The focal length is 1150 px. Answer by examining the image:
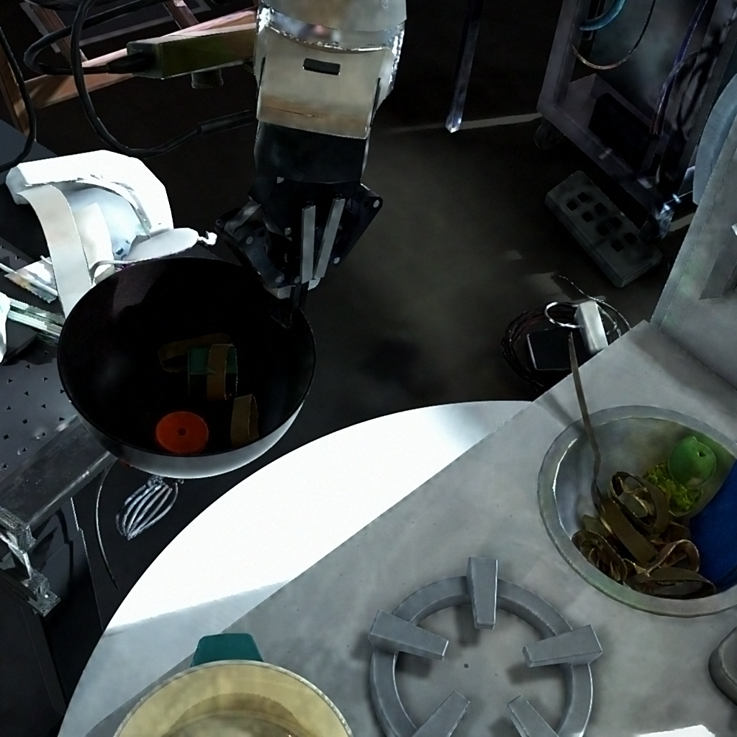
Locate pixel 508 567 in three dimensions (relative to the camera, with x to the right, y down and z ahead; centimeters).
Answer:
(8.9, 12.7, 73.0)

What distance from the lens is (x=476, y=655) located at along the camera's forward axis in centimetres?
69.1

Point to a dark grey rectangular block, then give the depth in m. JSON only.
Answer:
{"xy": [572, 209], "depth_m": 2.675}

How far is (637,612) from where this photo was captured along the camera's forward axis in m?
0.718

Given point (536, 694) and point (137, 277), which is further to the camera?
point (137, 277)

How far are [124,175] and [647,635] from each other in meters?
0.846

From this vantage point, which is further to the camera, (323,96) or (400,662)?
(400,662)

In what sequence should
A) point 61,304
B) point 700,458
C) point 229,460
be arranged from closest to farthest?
point 229,460 → point 700,458 → point 61,304

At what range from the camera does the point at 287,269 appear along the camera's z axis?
2.528ft

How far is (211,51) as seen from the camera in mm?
709

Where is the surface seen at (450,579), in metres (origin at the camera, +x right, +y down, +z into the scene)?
(0.051, 0.130, 0.708)

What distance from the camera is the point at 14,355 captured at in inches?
48.13

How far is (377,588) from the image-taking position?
2.340ft

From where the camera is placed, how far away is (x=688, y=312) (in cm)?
83.8

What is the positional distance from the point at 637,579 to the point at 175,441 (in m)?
0.321

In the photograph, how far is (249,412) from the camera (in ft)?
2.588

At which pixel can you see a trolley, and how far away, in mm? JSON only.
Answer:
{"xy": [667, 198], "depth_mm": 2509}

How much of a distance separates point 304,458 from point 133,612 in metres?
0.261

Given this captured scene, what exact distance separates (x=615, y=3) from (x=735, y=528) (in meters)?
1.918
